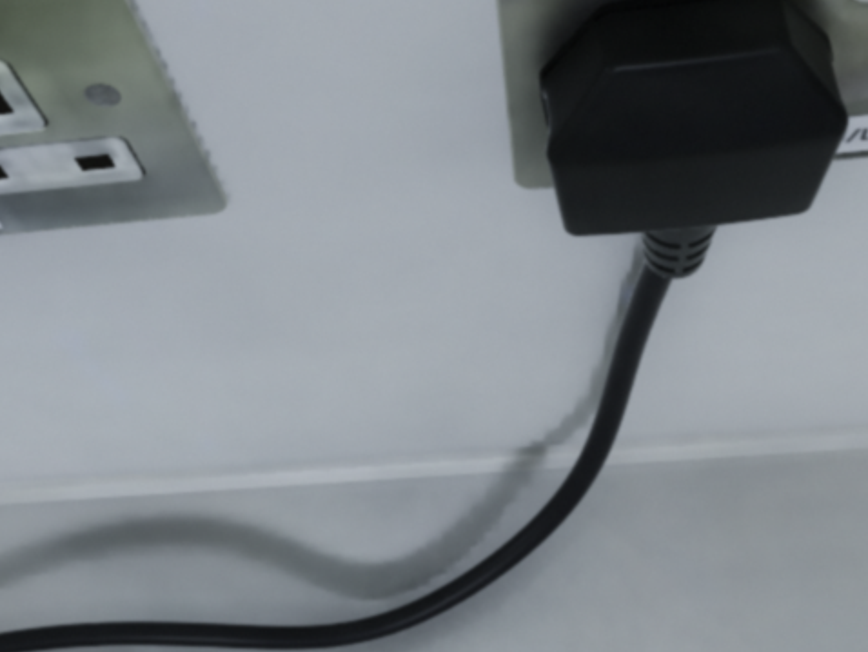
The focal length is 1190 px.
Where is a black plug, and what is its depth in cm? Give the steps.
Pixel: (736, 108)
Edges: (546, 152), (847, 115)
Span in pixels = √((847 - 546)² + (152 - 115)²) = 303 px
Physical span ≈ 4.9 cm
Depth = focal length × physical span / span in pixels = 1190 × 4.9 / 303 = 19.2 cm
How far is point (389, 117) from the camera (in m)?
0.226
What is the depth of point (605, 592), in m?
0.365
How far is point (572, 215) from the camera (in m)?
0.219
